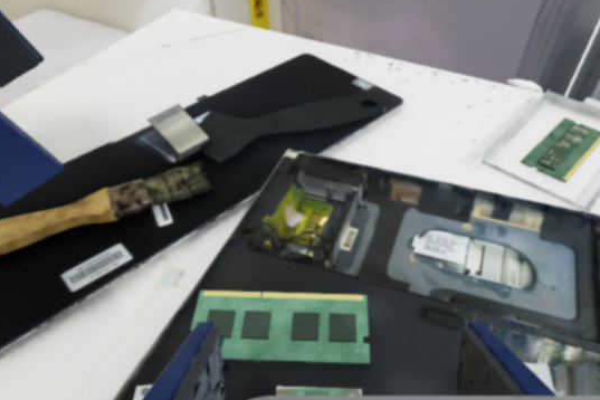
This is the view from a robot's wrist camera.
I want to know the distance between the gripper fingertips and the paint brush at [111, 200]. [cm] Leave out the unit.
18.3

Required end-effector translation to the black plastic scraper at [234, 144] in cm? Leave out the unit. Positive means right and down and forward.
(-5.7, -5.4, +18.4)

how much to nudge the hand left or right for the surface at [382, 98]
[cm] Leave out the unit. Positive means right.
+4.2

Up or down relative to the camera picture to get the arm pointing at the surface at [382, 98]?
up

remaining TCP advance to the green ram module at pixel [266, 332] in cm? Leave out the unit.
4.3

